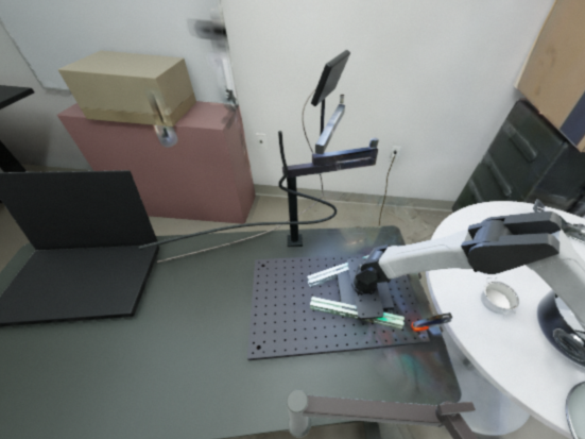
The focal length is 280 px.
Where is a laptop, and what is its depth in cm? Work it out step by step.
Position in the image: (69, 285)
Edges: (74, 171), (77, 320)
Size in pixels = √((77 − 74)² + (320 − 171)²) = 149 px
Actual size ≈ 38.3 cm
Depth = focal length × actual size ÷ size in pixels = 280 × 38.3 ÷ 149 = 72.0 cm
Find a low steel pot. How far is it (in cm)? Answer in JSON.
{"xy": [491, 298], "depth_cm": 85.2}
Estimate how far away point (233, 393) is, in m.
0.616
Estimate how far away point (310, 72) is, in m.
1.597
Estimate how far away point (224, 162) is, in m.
1.658
